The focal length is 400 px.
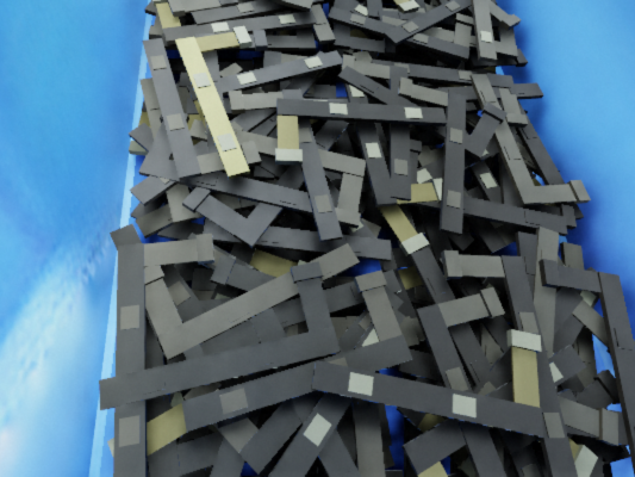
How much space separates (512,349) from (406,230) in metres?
0.03

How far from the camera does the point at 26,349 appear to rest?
0.05m

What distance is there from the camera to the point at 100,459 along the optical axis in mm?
71

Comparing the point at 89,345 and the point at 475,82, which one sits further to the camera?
the point at 475,82

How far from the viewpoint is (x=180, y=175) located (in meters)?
0.08

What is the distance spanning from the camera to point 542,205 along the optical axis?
9.7cm

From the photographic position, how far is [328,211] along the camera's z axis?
8.3cm

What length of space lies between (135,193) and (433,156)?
69 mm

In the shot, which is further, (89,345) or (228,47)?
(228,47)

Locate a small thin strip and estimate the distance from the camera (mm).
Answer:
(523, 372), 73 mm

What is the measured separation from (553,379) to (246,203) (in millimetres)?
69

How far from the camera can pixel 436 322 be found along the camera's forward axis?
0.08 metres

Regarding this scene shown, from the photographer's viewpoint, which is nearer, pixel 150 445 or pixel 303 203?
pixel 150 445

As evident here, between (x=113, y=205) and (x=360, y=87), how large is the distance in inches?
2.53

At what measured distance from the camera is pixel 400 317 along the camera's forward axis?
0.08 meters

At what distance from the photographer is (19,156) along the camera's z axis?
0.05 m

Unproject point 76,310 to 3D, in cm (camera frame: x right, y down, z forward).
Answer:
(-4.2, 1.2, 6.8)

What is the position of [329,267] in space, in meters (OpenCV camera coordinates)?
(0.002, 0.006, 0.079)
